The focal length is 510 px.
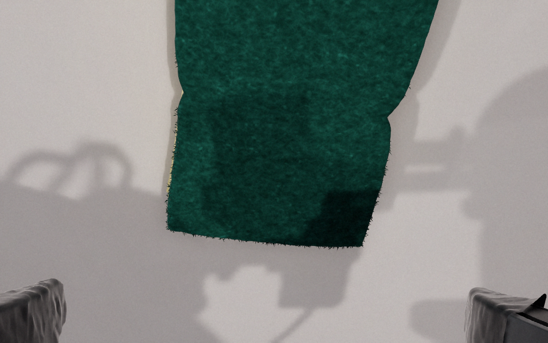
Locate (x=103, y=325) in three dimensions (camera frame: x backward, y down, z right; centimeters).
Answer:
(-23.7, 7.2, -8.0)

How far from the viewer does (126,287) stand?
22.5 cm

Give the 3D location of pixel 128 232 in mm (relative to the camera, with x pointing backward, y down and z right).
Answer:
(-209, 25, -60)

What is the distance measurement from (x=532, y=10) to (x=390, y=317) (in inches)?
5.76

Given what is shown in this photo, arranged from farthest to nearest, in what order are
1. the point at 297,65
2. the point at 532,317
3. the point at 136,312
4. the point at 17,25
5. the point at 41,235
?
the point at 136,312 > the point at 41,235 > the point at 17,25 > the point at 297,65 > the point at 532,317

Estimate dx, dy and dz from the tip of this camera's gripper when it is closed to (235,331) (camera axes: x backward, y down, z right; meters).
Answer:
(-0.130, 0.048, -0.015)

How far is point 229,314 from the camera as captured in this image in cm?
23.7

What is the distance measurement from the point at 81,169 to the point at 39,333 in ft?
0.330

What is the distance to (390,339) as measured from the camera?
25.1 centimetres

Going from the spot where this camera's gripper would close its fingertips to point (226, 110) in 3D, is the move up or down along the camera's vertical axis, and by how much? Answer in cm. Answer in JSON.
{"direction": "up", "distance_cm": 4.6}

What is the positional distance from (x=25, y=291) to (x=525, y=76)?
17.0 cm

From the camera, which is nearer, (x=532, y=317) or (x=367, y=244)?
(x=532, y=317)

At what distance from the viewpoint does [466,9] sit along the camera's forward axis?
6.57 inches

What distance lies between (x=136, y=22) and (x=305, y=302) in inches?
5.58

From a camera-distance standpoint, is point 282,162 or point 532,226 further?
point 532,226

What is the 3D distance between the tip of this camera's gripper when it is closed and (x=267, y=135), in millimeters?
57

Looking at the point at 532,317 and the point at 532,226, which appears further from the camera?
the point at 532,226

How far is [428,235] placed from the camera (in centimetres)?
21.7

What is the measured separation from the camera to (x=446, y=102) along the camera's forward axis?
0.184 metres

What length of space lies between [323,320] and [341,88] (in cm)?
13.4

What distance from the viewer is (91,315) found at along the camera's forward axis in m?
0.233

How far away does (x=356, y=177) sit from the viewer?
0.163m

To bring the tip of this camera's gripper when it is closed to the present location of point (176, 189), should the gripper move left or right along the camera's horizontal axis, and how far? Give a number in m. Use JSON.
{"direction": "left", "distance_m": 0.029}

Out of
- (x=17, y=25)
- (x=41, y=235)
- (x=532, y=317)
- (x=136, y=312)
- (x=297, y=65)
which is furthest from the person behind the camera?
(x=136, y=312)

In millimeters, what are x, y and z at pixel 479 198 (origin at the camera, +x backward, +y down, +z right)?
(-208, 11, 84)

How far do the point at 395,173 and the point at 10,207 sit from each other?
0.152 metres

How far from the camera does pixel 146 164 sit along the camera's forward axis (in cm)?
19.2
